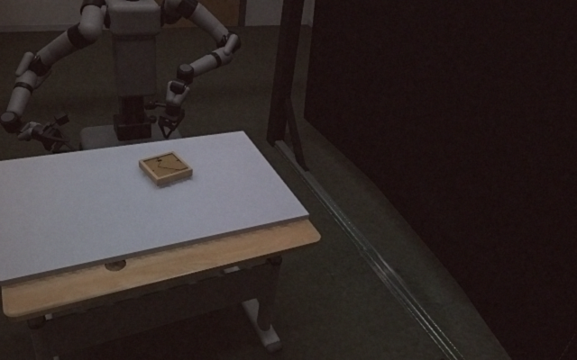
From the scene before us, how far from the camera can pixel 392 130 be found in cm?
225.4

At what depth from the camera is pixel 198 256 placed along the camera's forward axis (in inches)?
51.30

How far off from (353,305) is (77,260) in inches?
45.18

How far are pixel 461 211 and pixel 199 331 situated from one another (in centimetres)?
107.7

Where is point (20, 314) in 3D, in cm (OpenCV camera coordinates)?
(-58.0, 29.1, 108.5)

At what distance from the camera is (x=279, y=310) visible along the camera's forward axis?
1.93 meters

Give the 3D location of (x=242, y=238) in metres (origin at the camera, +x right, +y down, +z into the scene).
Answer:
(-0.128, 0.160, 1.383)

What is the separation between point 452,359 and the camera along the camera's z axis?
1.82 metres

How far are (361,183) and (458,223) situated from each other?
853mm

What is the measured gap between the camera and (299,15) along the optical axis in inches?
99.49

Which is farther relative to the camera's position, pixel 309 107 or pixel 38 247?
pixel 309 107

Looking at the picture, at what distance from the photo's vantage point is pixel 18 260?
3.888ft

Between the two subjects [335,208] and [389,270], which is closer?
[389,270]

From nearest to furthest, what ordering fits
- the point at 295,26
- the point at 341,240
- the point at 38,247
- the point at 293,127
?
the point at 38,247, the point at 341,240, the point at 295,26, the point at 293,127

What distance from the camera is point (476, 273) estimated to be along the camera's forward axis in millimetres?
1880

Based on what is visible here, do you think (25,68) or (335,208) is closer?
(25,68)

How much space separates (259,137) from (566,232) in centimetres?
187.7

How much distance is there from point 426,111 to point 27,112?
2.25 meters

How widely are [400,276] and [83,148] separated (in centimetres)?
157.6

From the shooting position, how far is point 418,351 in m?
1.86

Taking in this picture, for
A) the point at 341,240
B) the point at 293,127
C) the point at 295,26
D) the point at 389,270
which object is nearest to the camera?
the point at 389,270

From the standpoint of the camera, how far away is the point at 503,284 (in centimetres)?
173.8

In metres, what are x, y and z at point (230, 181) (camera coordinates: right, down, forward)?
(-0.181, 0.004, 1.565)
